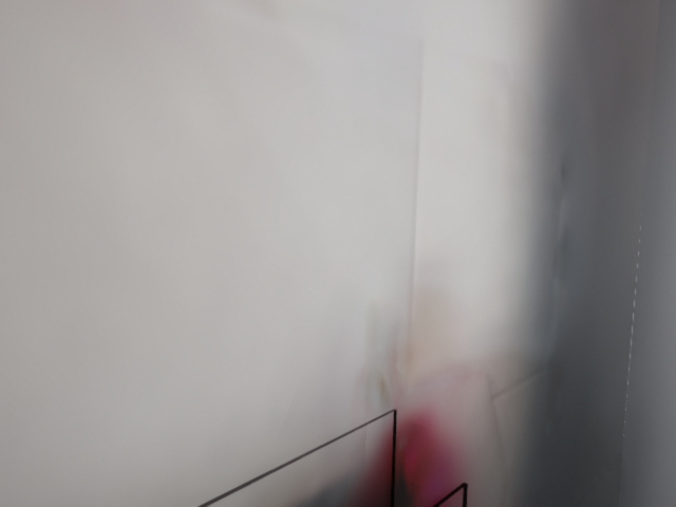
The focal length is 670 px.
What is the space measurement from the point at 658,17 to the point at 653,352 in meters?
0.531

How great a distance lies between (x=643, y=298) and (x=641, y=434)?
0.246 metres

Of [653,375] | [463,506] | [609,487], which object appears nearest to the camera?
[463,506]

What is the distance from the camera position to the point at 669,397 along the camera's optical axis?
125.8 centimetres

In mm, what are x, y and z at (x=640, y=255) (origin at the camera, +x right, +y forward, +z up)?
(445, 989, -2)

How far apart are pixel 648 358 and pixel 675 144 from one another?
0.351 meters

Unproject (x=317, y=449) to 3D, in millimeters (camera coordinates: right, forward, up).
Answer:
(-13, 411, -120)

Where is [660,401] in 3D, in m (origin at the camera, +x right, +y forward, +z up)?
(0.577, 1.202, -0.266)

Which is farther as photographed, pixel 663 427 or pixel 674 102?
pixel 663 427

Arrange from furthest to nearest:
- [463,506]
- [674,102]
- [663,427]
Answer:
[663,427] > [674,102] > [463,506]

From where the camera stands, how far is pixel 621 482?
3.392 ft

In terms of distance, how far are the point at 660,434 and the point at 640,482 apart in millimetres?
133

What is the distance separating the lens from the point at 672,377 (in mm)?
1263

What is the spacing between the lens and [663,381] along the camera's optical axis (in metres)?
1.207

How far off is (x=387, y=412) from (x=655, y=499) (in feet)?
3.311

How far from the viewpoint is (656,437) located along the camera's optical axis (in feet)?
3.946

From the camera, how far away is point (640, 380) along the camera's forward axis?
42.01 inches

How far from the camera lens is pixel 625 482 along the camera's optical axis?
105.5 centimetres

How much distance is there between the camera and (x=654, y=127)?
3.205ft

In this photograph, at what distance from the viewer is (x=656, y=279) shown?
3.554 feet

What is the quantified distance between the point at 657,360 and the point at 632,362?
0.171m

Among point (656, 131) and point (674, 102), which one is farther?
point (674, 102)

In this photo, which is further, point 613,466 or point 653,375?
point 653,375
